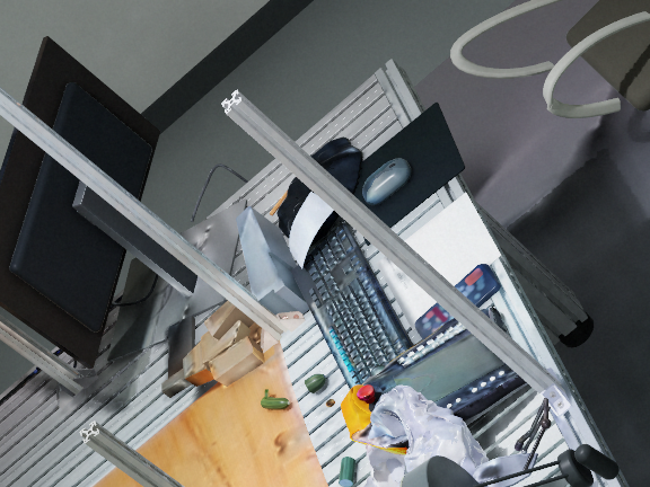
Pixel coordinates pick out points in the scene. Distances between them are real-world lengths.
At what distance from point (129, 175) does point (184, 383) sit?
42.1 centimetres

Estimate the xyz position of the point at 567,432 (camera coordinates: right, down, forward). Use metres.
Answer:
(0.377, 0.294, 3.908)

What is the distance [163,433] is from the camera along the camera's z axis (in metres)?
4.567

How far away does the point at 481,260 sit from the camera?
4.265m

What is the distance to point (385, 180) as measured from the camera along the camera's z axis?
451.3 cm

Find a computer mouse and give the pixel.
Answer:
[387, 171]

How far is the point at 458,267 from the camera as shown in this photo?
14.084 ft

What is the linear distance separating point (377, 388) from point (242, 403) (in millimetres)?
440

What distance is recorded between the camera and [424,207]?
4.448 meters

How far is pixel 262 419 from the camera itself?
14.448 ft

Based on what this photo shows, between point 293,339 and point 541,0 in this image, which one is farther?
point 541,0

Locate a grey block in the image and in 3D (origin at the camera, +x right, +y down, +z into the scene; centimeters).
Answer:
(258, 233), at (-12.1, -1.8, 458.3)

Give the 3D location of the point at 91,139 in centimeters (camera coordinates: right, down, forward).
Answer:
(-43.3, -19.4, 466.9)

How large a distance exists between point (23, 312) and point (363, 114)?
75.9 centimetres

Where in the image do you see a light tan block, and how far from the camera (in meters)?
(209, 342), 4.563 meters

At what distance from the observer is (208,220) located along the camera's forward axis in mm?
4847

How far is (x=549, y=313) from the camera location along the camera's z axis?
504.2 centimetres

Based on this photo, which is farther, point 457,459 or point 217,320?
point 217,320

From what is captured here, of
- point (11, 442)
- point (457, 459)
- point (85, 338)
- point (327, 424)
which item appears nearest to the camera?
point (457, 459)

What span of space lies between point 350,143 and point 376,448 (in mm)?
854
